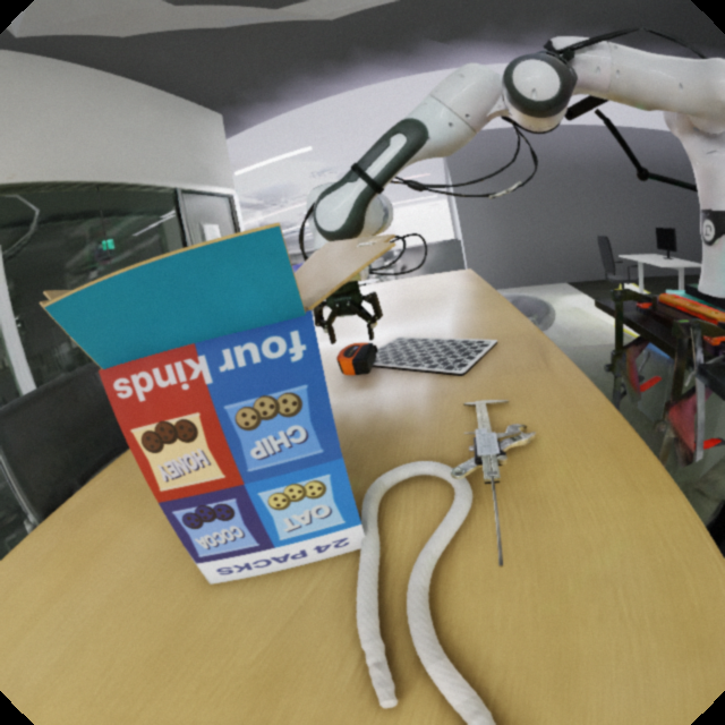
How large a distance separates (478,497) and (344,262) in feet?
0.884

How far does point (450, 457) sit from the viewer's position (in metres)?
0.403

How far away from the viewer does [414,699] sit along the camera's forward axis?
0.141 m

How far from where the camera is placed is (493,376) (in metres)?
0.593

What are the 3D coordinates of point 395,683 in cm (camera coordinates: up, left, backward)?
(-22.1, -2.3, -15.6)

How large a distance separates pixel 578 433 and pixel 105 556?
63.8cm

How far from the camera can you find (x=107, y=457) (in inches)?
23.48

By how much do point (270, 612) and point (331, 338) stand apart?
59.1cm

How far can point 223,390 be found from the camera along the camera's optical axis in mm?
218

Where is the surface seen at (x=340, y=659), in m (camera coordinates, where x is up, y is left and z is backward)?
(-0.221, 0.016, -0.181)

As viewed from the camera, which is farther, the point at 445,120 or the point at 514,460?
the point at 445,120

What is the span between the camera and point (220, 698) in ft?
0.478

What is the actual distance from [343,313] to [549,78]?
0.593m

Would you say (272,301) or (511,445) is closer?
(272,301)

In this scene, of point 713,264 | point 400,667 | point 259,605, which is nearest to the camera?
point 400,667

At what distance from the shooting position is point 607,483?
0.908 ft

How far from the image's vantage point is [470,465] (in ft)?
1.148
